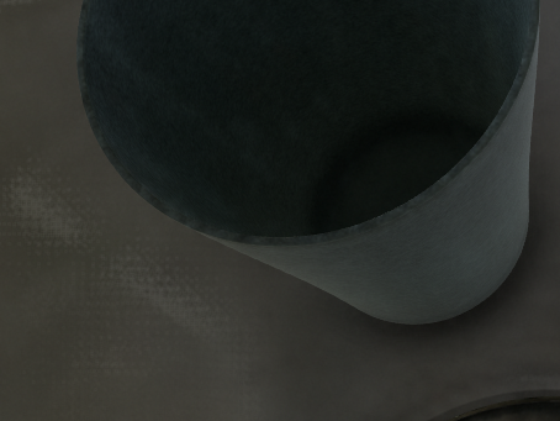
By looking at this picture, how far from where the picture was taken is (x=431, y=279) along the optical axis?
325 mm

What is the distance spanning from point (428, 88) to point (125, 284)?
10.0 centimetres

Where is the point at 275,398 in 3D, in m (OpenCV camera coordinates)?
(-0.001, 0.049, 0.387)

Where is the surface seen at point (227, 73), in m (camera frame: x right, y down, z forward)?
(-0.012, -0.031, 0.342)

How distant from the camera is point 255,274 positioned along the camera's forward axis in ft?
1.313

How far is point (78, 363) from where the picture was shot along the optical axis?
0.405m

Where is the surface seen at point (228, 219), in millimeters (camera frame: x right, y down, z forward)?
(-11, 2, 328)

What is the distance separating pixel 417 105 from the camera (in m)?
0.392

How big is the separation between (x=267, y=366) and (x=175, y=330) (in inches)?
1.10

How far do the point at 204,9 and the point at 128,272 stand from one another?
10.8 centimetres

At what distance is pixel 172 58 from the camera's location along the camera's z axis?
32.1cm

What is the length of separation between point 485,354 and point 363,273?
91 mm

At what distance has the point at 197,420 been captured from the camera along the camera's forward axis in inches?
15.39

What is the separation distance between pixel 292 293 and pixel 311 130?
45 mm

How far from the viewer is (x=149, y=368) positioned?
0.399m

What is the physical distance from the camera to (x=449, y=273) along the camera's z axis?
0.328m

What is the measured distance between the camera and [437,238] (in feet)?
0.951
